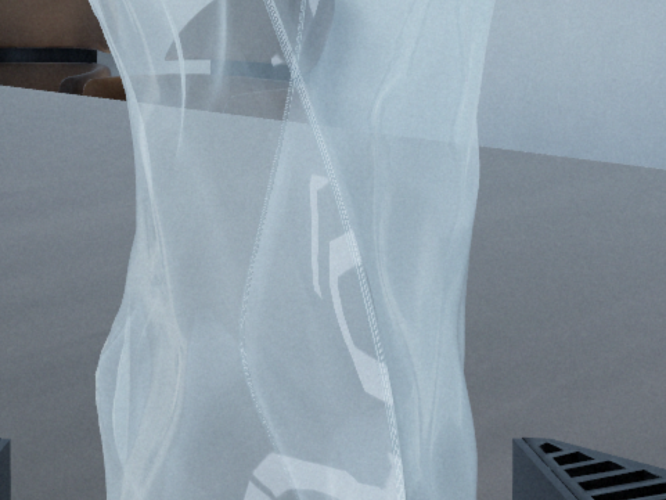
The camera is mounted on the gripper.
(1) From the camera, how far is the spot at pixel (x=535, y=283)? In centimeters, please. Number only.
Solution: 71.9
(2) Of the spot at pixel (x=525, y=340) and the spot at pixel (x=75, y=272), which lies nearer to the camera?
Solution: spot at pixel (x=525, y=340)
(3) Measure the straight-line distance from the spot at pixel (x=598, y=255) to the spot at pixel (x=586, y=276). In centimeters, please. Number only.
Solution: 5.2
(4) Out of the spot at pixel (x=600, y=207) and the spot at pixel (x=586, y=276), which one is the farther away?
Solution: spot at pixel (x=600, y=207)
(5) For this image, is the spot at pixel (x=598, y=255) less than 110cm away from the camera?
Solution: Yep.
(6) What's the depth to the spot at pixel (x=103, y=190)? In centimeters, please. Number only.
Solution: 94.6
